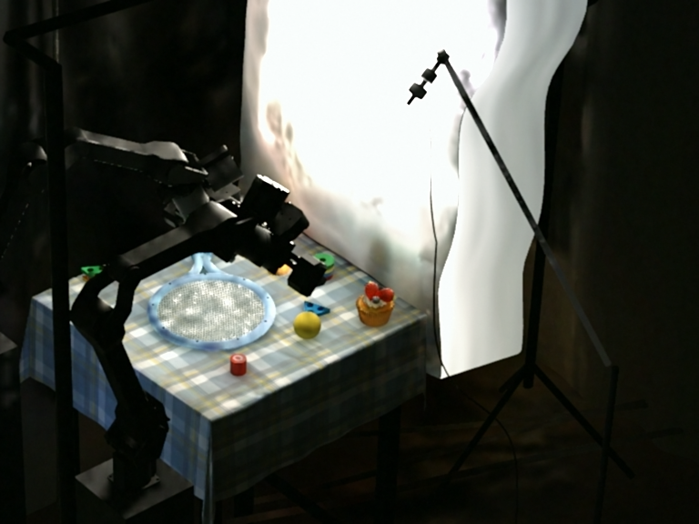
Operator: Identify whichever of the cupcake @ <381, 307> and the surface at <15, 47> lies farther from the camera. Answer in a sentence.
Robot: Between the cupcake @ <381, 307> and the surface at <15, 47>, the one lying at greater depth is the cupcake @ <381, 307>.
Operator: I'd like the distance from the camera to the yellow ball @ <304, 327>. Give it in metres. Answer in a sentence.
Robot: Seen from the camera, the yellow ball @ <304, 327> lies at a depth of 4.34 meters.
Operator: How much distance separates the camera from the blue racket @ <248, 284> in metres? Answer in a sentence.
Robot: The blue racket @ <248, 284> is at a depth of 4.47 meters.
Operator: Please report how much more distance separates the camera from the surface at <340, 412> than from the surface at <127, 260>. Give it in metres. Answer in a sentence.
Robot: Seen from the camera, the surface at <340, 412> lies further off than the surface at <127, 260> by about 0.61 meters.
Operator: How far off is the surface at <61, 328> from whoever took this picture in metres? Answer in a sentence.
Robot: Relative to the camera, the surface at <61, 328> sits at a depth of 3.06 meters.
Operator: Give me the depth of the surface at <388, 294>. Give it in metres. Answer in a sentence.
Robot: The camera depth at the surface at <388, 294> is 4.38 meters.
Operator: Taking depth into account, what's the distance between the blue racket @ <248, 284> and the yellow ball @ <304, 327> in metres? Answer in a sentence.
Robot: The distance from the blue racket @ <248, 284> to the yellow ball @ <304, 327> is 0.19 meters.
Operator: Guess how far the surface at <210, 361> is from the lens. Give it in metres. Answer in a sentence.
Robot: The distance from the camera to the surface at <210, 361> comes out to 4.30 meters.
